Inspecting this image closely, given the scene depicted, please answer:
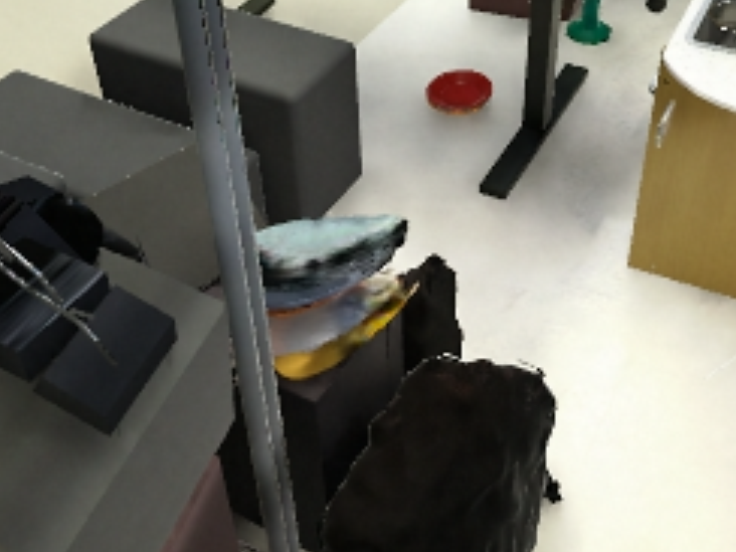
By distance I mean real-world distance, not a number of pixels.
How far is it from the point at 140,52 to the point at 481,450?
1265 millimetres

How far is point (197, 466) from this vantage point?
114.7 centimetres

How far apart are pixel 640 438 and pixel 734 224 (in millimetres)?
480

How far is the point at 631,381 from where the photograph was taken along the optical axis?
2.029m

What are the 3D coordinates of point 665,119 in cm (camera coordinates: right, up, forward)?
(55.2, 29.2, 189.4)

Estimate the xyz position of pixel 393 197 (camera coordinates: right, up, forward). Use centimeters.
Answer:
(6.2, 19.0, 246.3)

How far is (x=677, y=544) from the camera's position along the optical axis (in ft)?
5.818

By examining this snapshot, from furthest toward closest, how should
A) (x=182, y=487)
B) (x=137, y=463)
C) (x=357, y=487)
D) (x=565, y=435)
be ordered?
(x=565, y=435)
(x=357, y=487)
(x=182, y=487)
(x=137, y=463)

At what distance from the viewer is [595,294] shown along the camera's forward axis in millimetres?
2204

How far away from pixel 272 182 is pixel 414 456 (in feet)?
3.275

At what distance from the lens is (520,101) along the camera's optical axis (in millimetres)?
2734

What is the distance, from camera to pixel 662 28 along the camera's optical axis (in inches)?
117.09

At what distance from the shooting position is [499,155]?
256.6 centimetres

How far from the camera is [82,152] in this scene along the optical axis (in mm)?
2246

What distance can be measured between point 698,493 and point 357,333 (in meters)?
0.738

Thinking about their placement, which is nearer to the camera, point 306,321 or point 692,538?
point 306,321

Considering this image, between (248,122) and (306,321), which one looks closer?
(306,321)
